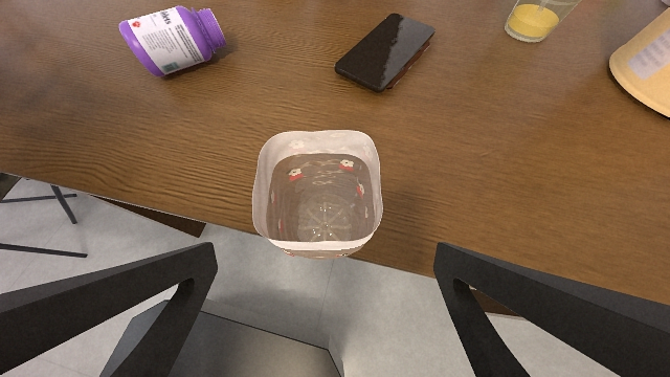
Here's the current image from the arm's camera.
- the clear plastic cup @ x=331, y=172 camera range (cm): 16.6
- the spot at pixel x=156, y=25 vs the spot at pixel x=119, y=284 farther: spot at pixel x=156, y=25
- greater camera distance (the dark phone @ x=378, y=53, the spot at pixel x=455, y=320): dark phone @ x=378, y=53
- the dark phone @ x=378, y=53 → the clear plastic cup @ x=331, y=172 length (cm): 20.9
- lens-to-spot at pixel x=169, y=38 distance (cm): 24.6
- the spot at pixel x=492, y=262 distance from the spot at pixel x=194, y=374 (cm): 76.8
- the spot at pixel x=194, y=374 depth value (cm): 54.2
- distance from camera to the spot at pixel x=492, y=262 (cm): 6.0
